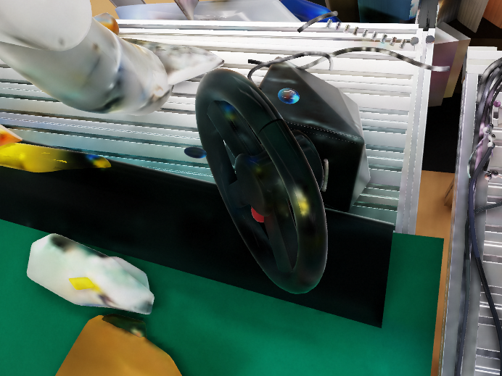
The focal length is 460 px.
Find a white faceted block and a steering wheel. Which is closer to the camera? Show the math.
White faceted block: at (43, 266), depth ≈ 75.2 cm
Steering wheel: at (309, 117), depth ≈ 60.6 cm
Compare the depths: 60.6 < 75.2
Answer: steering wheel
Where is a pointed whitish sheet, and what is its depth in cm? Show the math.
Pixel: (178, 69)
Edges: (168, 84), (173, 44)
Span in the image = √((173 − 168)² + (84 − 44)²) = 40 px
True span ≈ 6.7 cm
Depth = focal length × true span / span in the image = 460 × 6.7 / 40 = 77.0 cm
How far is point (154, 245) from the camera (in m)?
0.751
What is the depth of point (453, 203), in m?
0.656
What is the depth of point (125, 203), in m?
0.754
